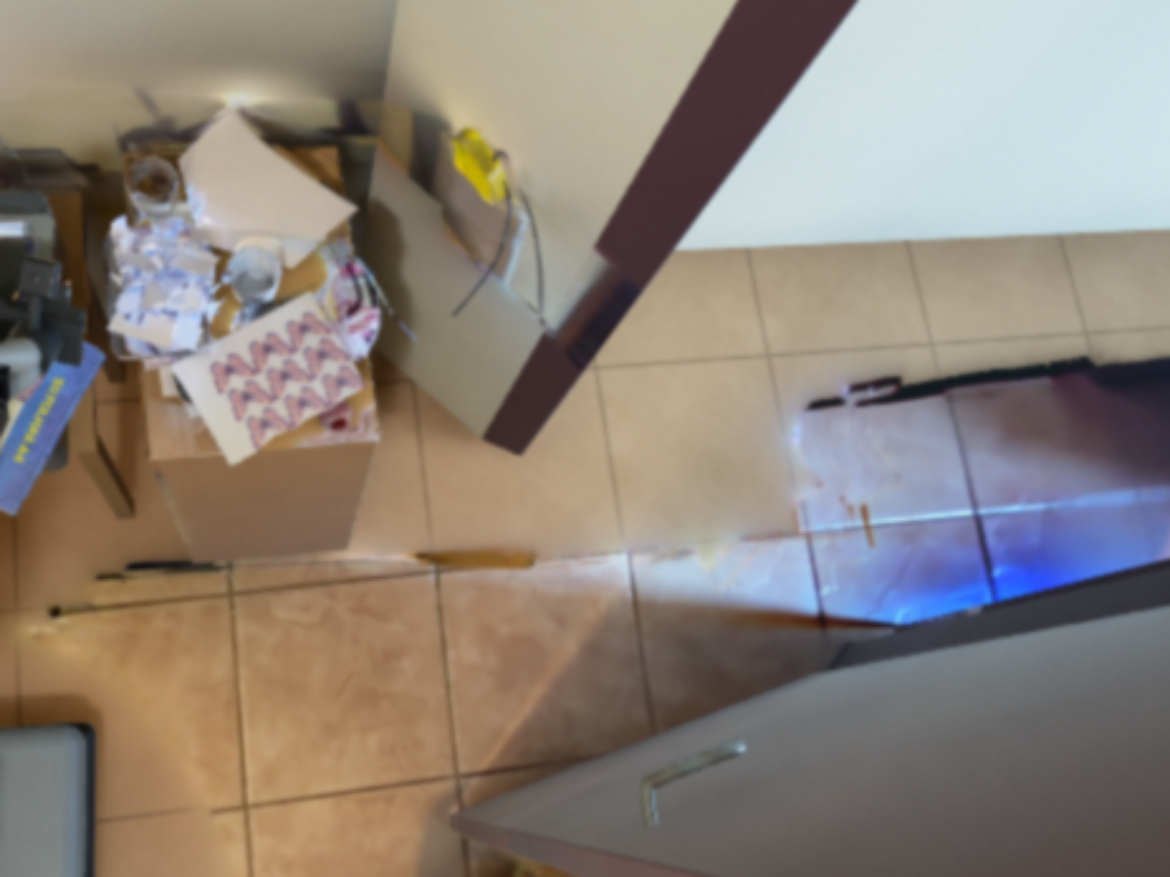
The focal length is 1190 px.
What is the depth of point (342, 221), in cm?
170.2
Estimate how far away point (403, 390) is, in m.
2.577
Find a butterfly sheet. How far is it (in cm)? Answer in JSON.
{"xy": [259, 398], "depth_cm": 159.4}
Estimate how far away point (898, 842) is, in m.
0.802
